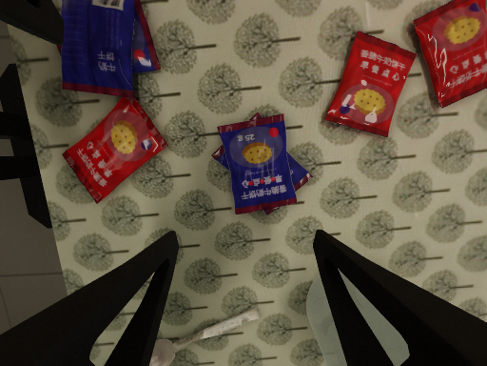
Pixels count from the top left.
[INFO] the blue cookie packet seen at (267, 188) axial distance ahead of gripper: 8.5 cm
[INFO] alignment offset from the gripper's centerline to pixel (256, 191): Right 1.3 cm and down 1.9 cm
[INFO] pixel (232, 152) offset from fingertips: Left 1.2 cm, up 1.8 cm and forward 9.8 cm
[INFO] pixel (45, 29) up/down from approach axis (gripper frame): Up 10.3 cm
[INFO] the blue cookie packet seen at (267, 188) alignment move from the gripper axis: Right 2.5 cm and down 1.6 cm
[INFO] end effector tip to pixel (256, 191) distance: 8.8 cm
